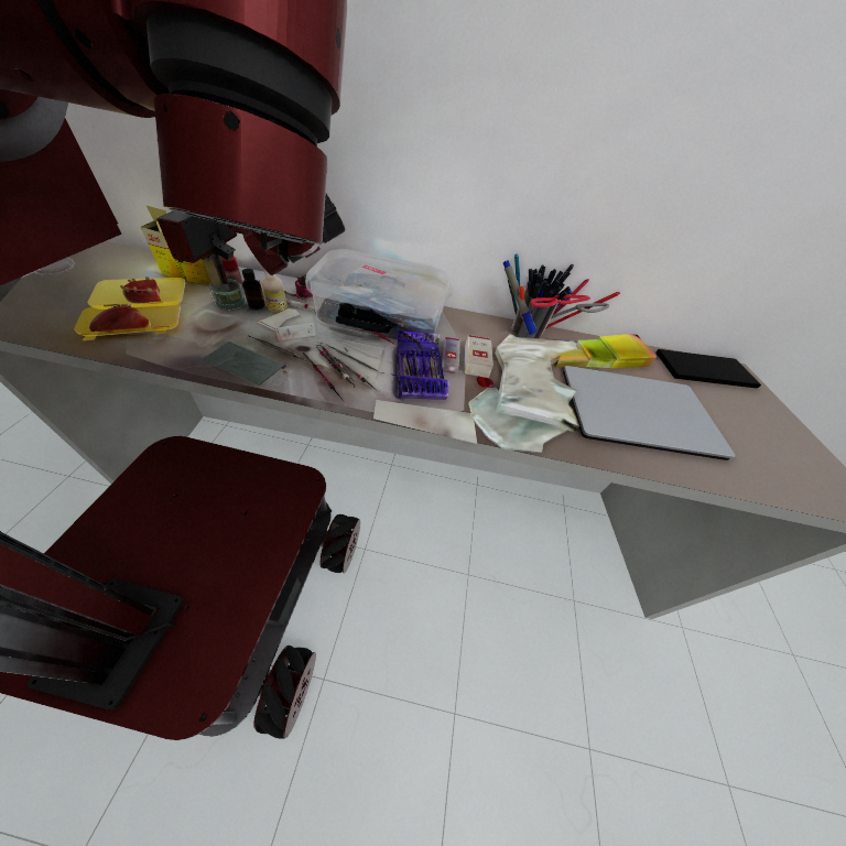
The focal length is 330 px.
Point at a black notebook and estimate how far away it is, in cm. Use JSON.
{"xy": [680, 360], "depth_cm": 87.2}
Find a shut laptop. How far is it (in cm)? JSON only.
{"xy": [649, 404], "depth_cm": 73.0}
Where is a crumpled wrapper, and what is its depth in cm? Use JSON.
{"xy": [538, 384], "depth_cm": 69.1}
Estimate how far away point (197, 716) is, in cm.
61.4
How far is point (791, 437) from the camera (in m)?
0.74
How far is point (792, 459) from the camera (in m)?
0.69
